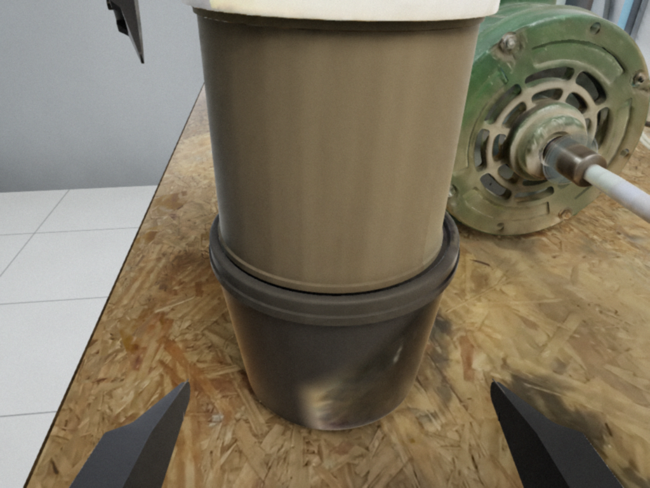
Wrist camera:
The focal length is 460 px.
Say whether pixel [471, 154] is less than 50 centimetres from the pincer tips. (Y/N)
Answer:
Y
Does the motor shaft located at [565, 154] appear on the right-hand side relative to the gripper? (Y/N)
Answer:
Y
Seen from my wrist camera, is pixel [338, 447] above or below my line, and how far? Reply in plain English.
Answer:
Go 7.3 centimetres down.
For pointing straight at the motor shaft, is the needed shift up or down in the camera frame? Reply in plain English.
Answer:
The answer is up.
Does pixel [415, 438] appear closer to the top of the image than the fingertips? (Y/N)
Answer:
N.
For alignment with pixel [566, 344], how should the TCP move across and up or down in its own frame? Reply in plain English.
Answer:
The gripper should go 14.6 centimetres right and 5.5 centimetres down.
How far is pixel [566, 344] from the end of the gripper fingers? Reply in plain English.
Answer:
The gap is 18.9 centimetres.
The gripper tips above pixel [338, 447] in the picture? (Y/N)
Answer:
Y.
